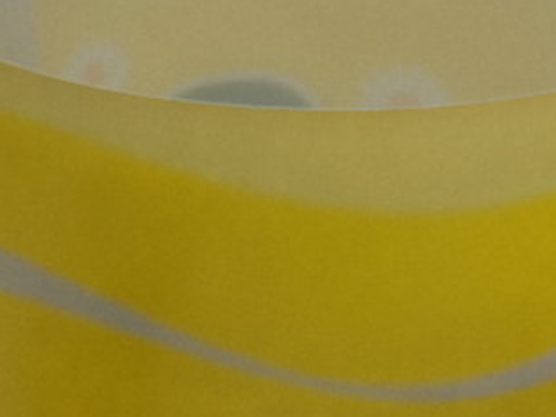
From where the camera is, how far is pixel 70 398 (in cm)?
8.8

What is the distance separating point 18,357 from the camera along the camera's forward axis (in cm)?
8.9

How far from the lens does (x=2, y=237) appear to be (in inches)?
3.35

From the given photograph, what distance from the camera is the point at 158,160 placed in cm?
7.8

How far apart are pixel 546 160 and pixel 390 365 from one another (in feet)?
0.046

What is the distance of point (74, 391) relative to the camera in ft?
0.286

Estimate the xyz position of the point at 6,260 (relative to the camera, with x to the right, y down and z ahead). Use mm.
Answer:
(-16, 3, 86)

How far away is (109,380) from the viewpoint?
0.085 m

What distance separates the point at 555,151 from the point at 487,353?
0.012m

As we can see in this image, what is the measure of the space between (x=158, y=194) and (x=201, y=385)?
0.46 inches

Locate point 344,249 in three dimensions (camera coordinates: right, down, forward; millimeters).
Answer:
(3, 2, 79)

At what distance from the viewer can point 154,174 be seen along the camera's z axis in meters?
0.079

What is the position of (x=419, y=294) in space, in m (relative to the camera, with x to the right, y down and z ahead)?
(0.008, 0.005, 0.080)

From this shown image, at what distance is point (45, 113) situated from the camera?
8.0 cm

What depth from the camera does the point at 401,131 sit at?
7.7 cm

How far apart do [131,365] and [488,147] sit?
2.4cm
